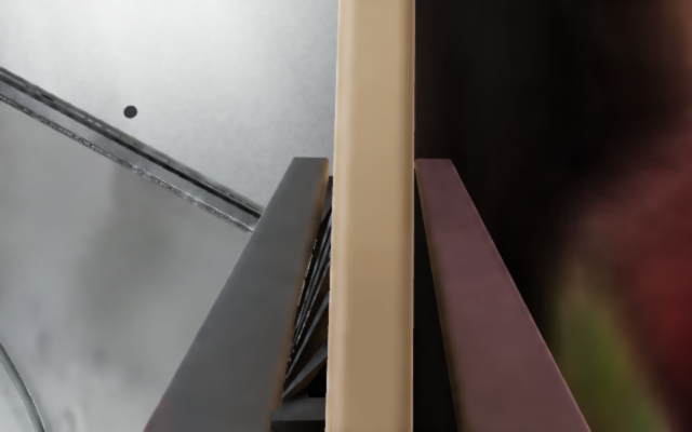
Estimate how far from the lens the spot at pixel column 251, row 160 is.
About 21.9 inches.
How far away does the spot at pixel column 656, row 73 sit from the point where this was shot?
About 4.0 inches.
Not the pixel distance, the real one: how far is the spot at pixel column 656, row 73 from the spot at pixel column 556, row 135?
About 0.6 inches.
